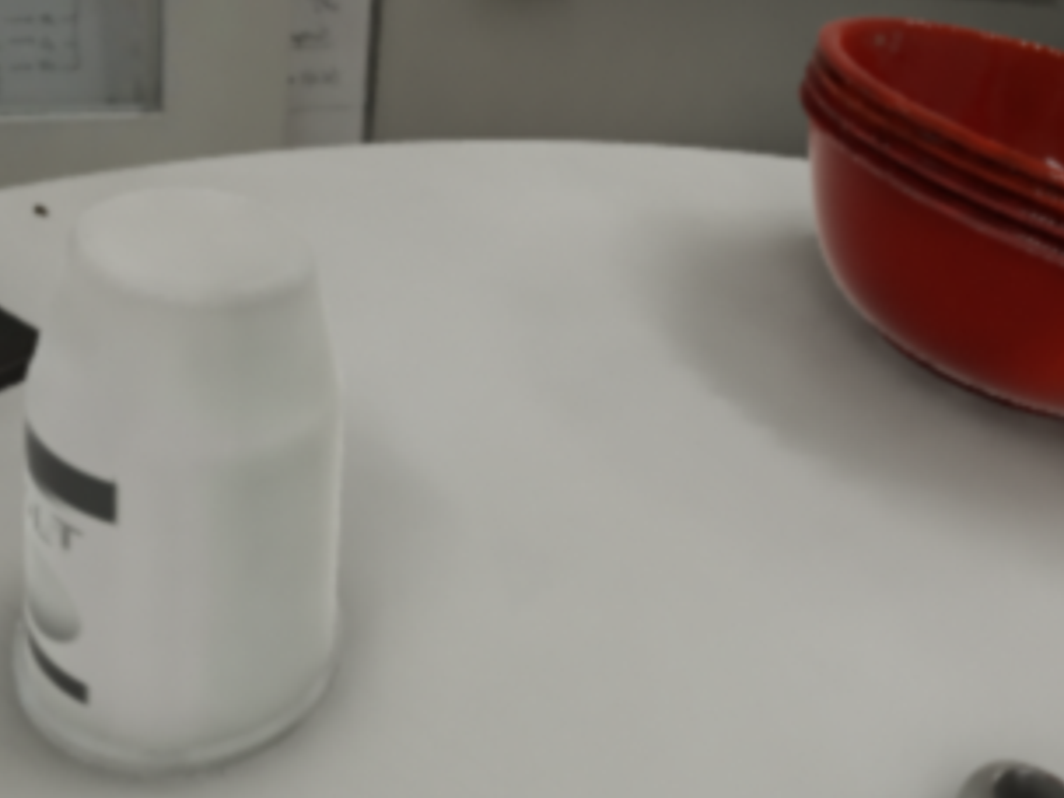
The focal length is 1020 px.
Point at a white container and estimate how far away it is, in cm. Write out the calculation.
Position in the image: (152, 642)
Opposite edges: (178, 189), (178, 777)
Size in the image = 777 - 189 = 588 px
True size: about 7.8 cm
Depth = focal length * true size / size in the image = 1020 * 7.8 / 588 = 13.5 cm
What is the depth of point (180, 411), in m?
0.113
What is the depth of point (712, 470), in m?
0.225
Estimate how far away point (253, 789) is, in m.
0.140
